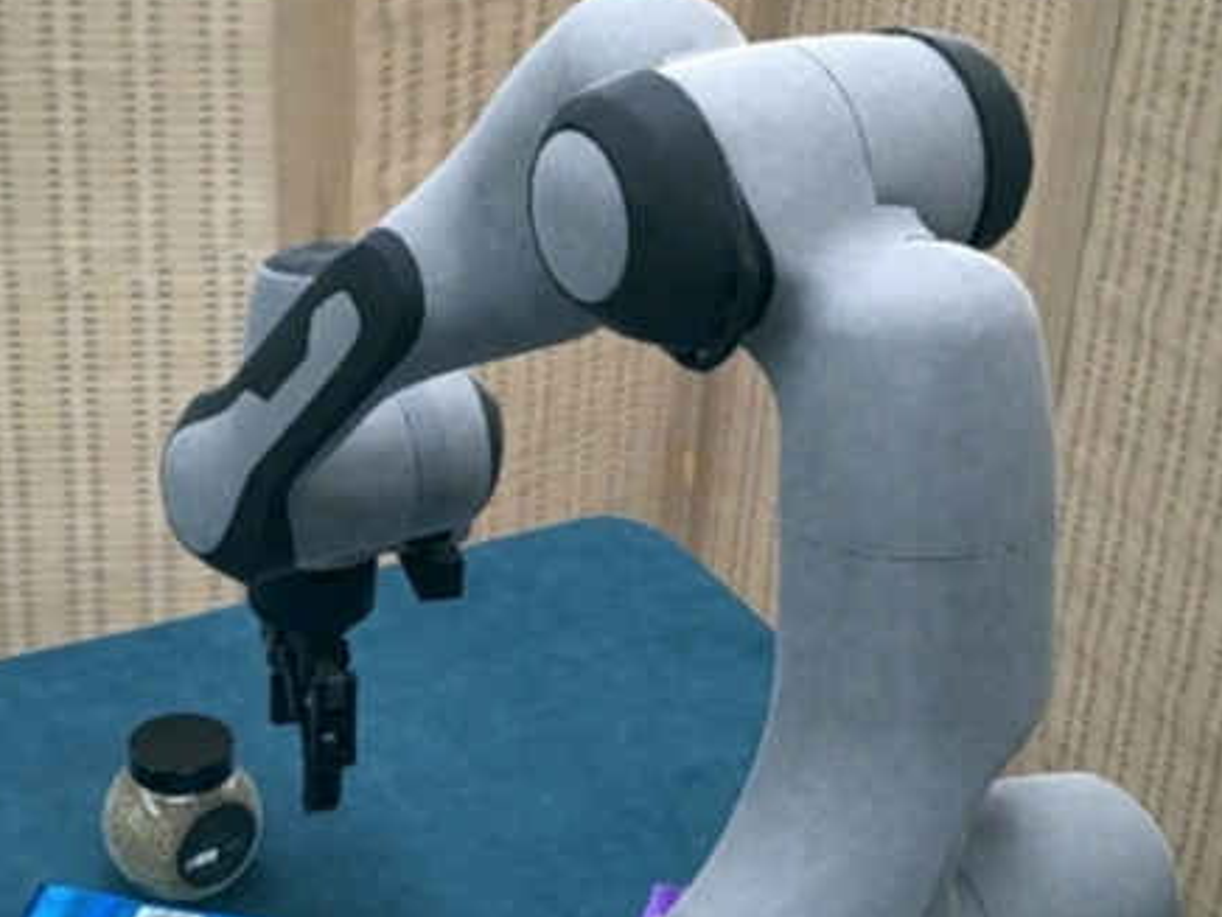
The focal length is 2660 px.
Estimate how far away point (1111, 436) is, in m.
2.206
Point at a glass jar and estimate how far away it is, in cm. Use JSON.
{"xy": [177, 834], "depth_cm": 162.8}
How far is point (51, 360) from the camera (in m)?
2.275
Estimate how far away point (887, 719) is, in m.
1.025
